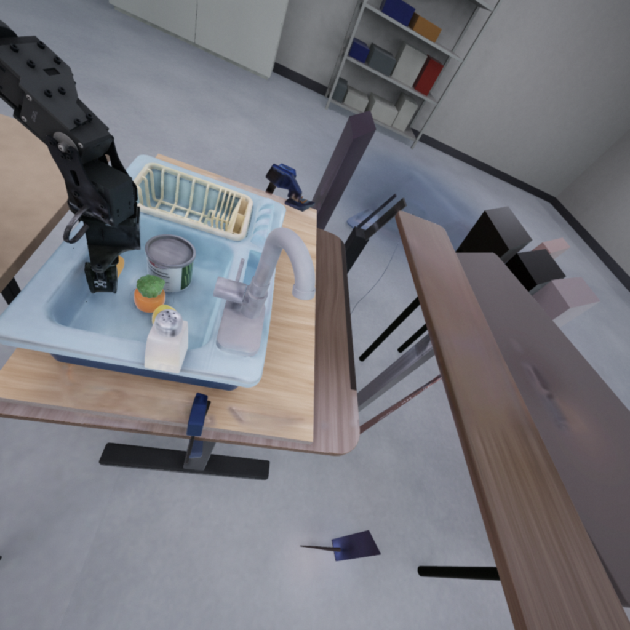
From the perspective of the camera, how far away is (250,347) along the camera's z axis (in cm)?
37.2

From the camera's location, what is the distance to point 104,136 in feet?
0.843

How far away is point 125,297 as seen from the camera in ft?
1.386

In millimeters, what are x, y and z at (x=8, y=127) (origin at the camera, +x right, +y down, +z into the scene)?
(-642, -393, 638)

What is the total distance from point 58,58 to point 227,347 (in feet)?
0.951

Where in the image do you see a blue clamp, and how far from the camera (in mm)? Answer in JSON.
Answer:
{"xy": [194, 446], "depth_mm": 400}

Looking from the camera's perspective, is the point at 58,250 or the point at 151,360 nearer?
the point at 151,360

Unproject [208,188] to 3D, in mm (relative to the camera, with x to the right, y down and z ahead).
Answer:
(-191, -226, 543)

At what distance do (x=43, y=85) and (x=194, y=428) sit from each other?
0.332 metres

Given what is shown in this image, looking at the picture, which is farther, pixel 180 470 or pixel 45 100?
pixel 180 470

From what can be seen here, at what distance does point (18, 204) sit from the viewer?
536 mm

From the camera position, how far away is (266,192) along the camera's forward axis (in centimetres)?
76.2

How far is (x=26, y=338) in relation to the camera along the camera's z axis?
29.8cm

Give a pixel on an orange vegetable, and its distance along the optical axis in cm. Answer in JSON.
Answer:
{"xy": [146, 288], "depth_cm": 39.2}

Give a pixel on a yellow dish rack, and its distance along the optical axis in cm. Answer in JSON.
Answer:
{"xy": [239, 222], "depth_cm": 54.0}

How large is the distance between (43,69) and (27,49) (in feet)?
0.049

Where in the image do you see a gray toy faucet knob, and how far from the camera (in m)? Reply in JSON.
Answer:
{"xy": [229, 287], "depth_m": 0.364}

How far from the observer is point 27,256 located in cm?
50.3

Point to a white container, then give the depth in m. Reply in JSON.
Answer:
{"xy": [162, 341], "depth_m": 0.288}

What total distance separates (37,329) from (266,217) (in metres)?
0.355

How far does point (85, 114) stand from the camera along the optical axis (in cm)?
24.8

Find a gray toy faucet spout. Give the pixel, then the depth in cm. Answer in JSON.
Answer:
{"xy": [276, 246], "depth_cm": 30.9}

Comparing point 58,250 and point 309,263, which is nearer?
point 309,263
